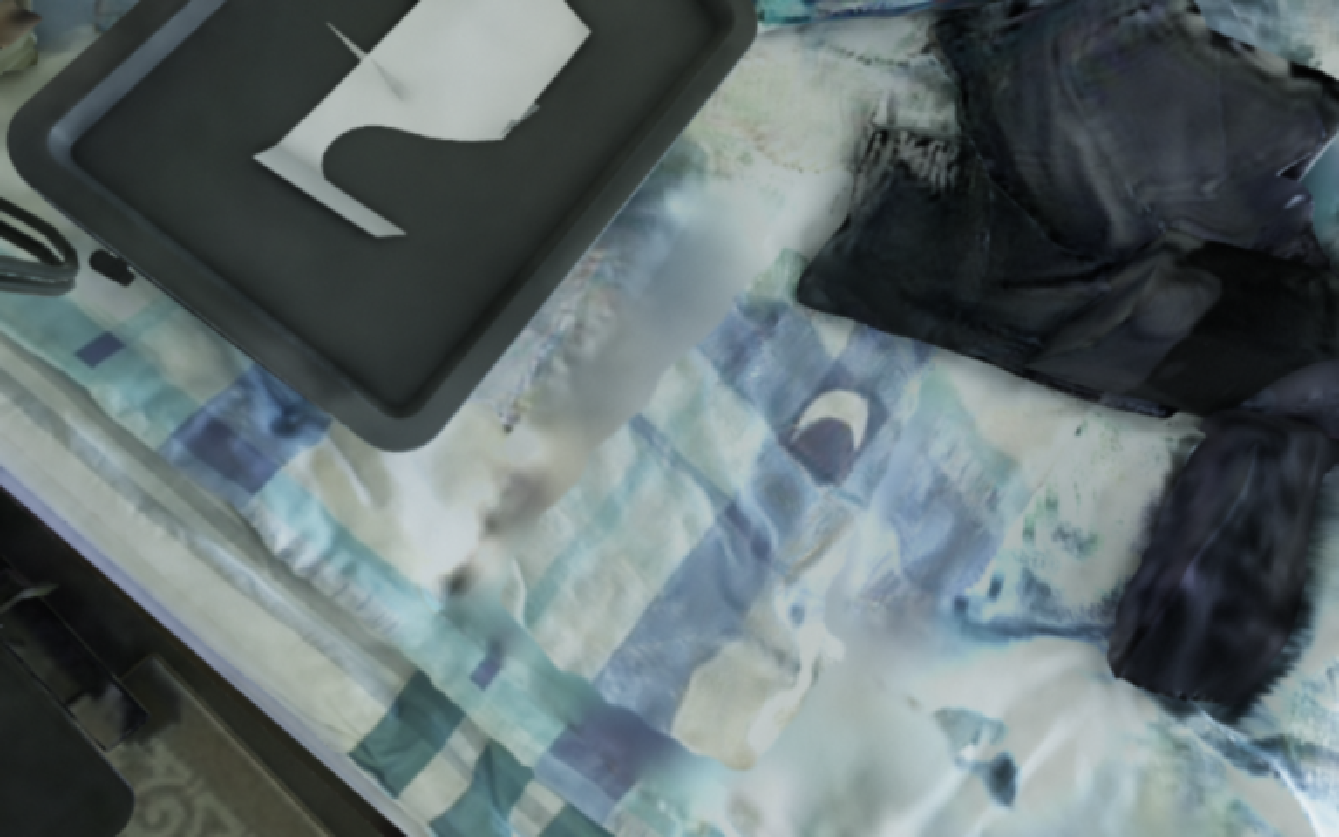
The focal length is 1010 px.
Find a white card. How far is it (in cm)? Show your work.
Position in the image: (461, 68)
Opposite edges: (376, 45), (466, 140)
Size in pixels = √((466 − 376)² + (140 − 45)²) = 131 px
Real size ≈ 6.9 cm
Depth = focal length × real size / size in pixels = 1010 × 6.9 / 131 = 53.2 cm
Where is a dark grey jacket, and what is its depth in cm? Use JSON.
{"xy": [1151, 124], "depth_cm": 73.6}
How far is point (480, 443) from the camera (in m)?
0.660
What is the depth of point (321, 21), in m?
0.555
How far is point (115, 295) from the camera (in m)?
0.590
